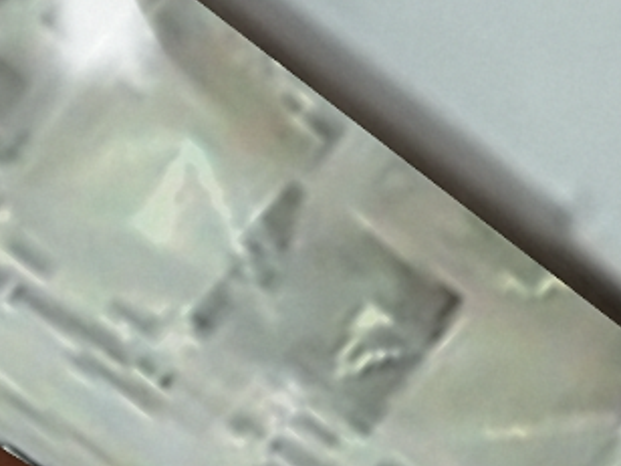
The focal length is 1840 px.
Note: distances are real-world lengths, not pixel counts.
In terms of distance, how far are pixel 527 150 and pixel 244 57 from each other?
0.268 feet

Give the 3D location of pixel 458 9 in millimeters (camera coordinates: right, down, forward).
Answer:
(10, -15, 122)

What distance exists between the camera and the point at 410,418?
215 mm

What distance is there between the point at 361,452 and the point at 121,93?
0.05 metres

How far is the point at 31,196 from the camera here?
0.20 metres

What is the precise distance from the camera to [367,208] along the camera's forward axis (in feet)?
0.68

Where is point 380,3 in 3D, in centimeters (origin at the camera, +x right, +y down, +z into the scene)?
(0.5, -1.5, 12.2)

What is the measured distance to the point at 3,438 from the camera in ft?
0.70

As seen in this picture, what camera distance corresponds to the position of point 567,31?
12.3 centimetres

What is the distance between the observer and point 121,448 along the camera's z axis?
21.4 cm

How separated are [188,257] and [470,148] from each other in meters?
0.09

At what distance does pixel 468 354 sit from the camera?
0.700ft

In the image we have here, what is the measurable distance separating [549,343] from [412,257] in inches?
0.77

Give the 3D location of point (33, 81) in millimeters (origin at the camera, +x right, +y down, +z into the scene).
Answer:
(-30, -16, 202)

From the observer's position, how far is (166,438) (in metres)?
0.21

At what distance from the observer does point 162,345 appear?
21.1cm
